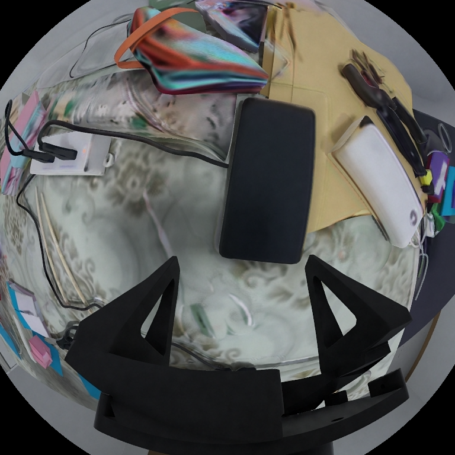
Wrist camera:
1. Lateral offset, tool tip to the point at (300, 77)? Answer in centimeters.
For the fingers to line up with the point at (300, 77), the hand should shift 7.3cm to the right.
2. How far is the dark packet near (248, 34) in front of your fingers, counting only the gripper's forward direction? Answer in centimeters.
The fingertips would come level with the dark packet near (248, 34) after a forward move of 15.3cm.
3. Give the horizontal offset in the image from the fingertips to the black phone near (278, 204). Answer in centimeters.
The lateral shift required before the jaws line up with the black phone near (278, 204) is 3.6cm to the right.
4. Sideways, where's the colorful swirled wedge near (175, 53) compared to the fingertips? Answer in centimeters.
The left-right offset of the colorful swirled wedge near (175, 53) with respect to the end effector is 5.1cm to the left.
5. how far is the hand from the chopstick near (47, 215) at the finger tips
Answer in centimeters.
The distance separating the chopstick near (47, 215) from the fingertips is 28.2cm.
